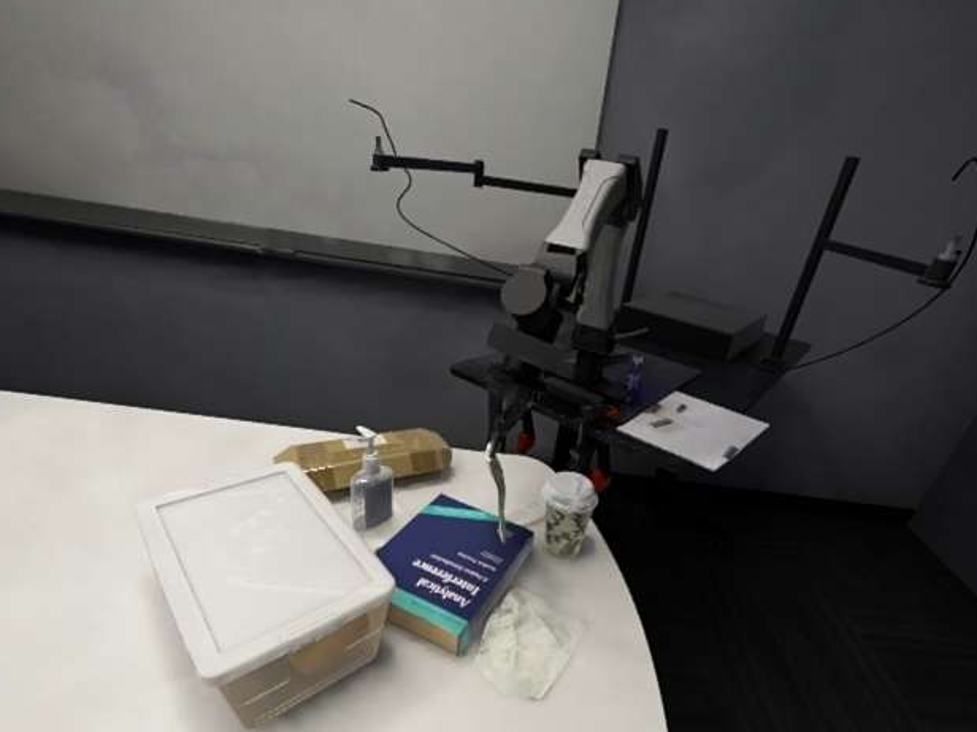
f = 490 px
object width the white napkin seen at (514, 648) ... 11.8 cm
depth at the white napkin seen at (514, 648) ... 66.1 cm
foreground pick, the clear sanitizer bottle seen at (379, 490) vs the lidded plastic container seen at (321, 669) ... The lidded plastic container
